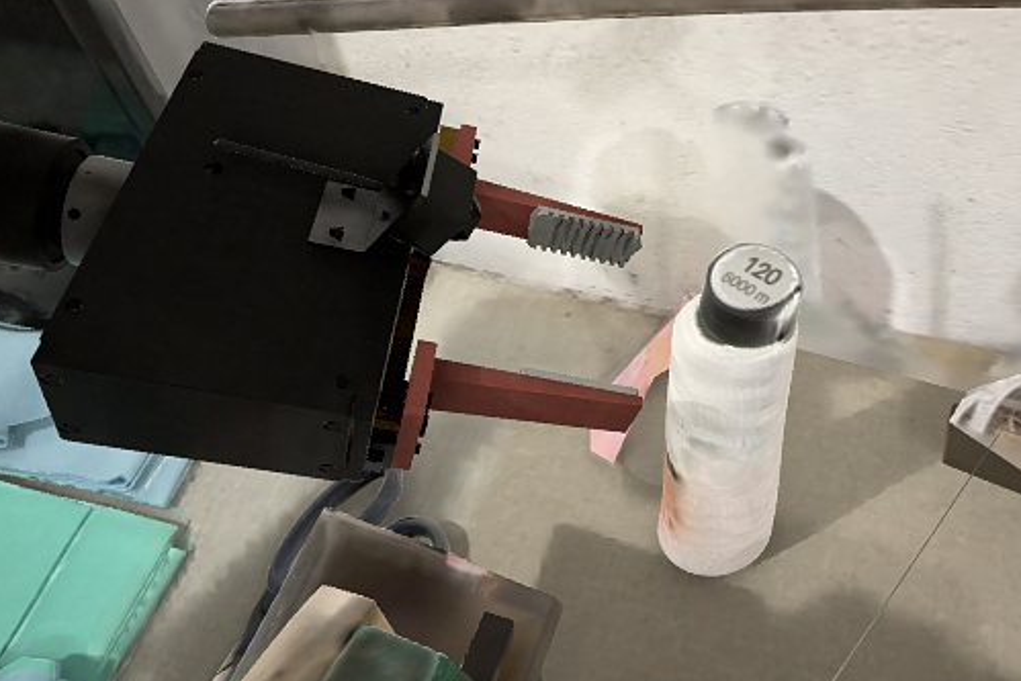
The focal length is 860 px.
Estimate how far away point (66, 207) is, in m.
0.259
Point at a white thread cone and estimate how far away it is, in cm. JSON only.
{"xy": [753, 311], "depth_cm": 29.3}
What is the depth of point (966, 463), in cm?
42.7
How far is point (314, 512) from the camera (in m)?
0.450
